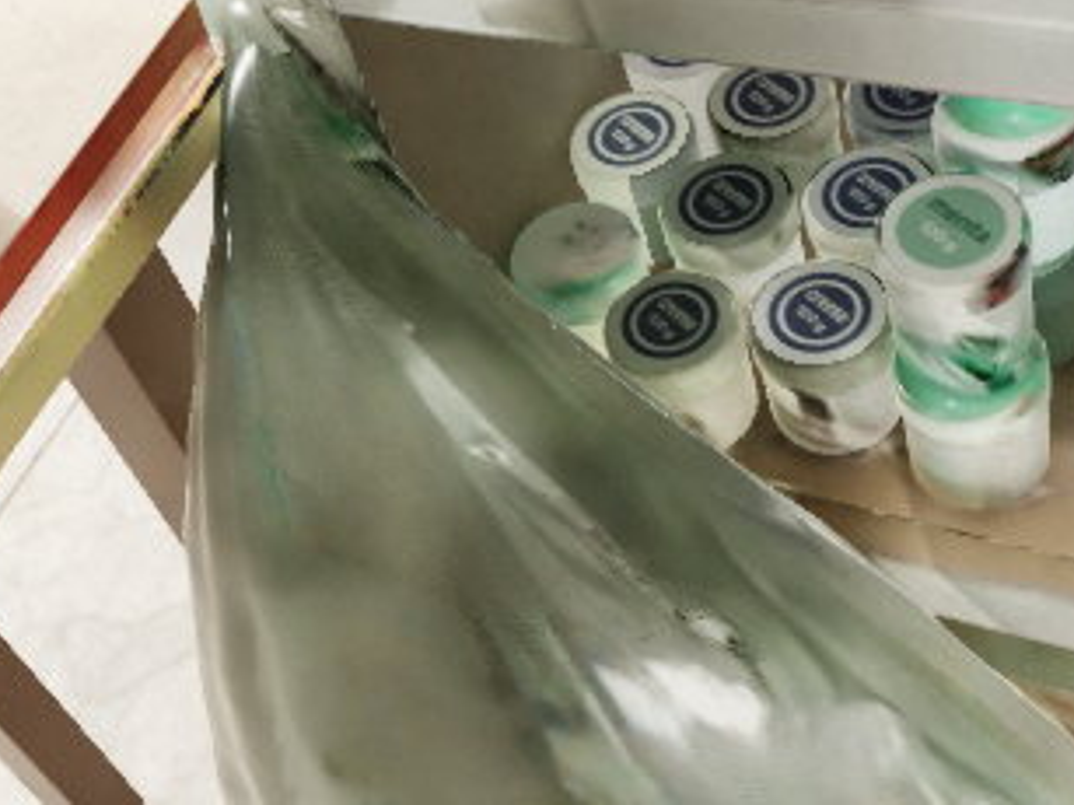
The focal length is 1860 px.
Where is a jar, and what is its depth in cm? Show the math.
Pixel: (977, 285)
Edge pixels: (953, 172), (953, 384)
Apparent size = 384 - 172 = 212 px
Real size ≈ 7.9 cm
Distance from the camera = focal length * real size / apparent size = 1860 * 7.9 / 212 = 69.3 cm
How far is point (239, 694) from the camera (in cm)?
70.4
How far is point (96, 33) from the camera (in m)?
0.625
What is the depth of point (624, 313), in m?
0.762
